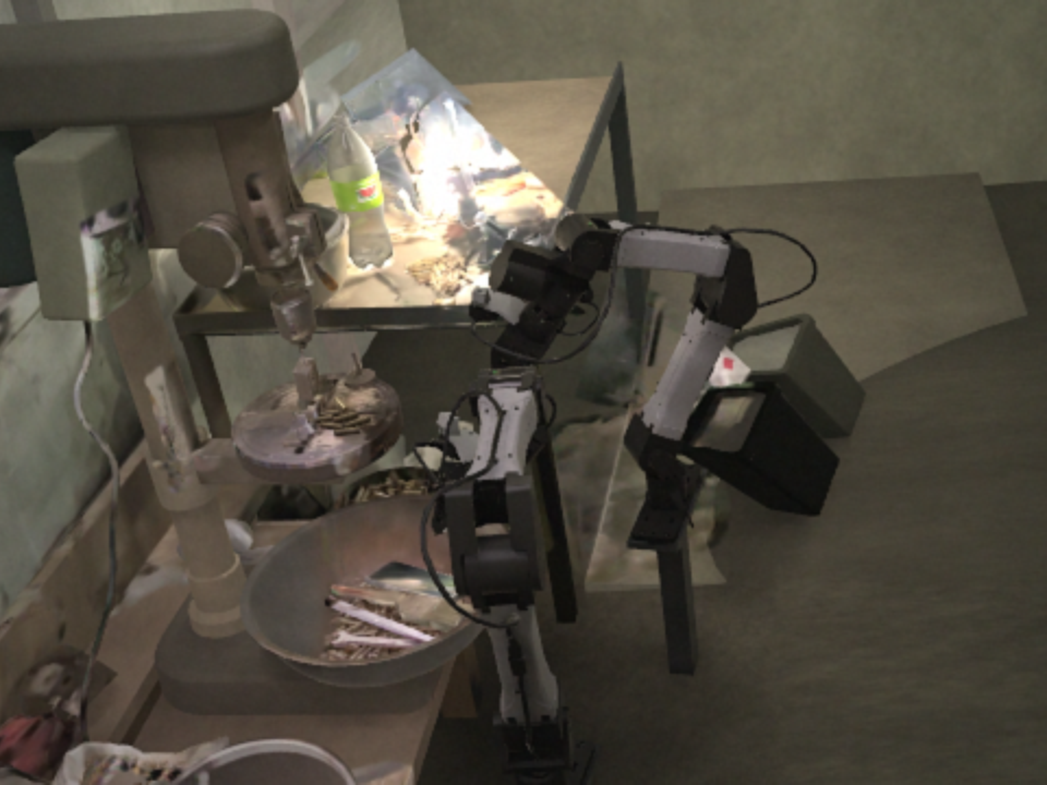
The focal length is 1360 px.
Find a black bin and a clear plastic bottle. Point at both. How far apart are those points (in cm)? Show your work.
Black bin: pixel (775, 465), depth ≈ 240.9 cm
Clear plastic bottle: pixel (350, 155), depth ≈ 225.8 cm
Offset in the image plane ≈ 89.2 cm
Depth offset = 240.9 − 225.8 = 15.1 cm
Distance = √(offset in the image plane² + depth offset²) = √(89.2² + 15.1²) = 90.5 cm
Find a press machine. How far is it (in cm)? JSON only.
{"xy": [25, 123], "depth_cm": 149.6}
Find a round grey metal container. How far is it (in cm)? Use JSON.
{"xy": [275, 600], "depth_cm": 188.3}
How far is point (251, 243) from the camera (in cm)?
157.7
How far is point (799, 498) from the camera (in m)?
2.499
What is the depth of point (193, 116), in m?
1.464
